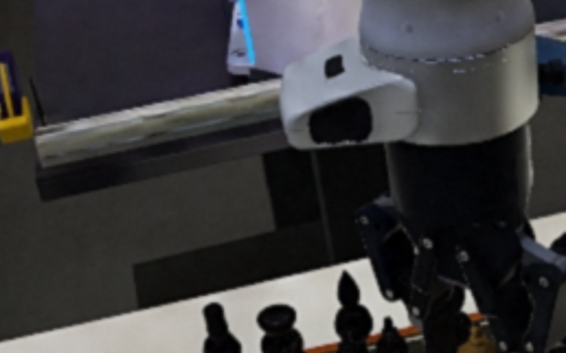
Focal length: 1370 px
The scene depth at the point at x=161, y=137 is 112.6cm.
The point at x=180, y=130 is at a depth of 112.6cm.
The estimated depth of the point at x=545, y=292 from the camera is 69.5cm.
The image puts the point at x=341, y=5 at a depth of 114.2cm.
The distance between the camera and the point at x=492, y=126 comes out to 66.4cm.
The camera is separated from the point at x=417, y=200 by 69.8cm.
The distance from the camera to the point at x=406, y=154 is 68.8cm.
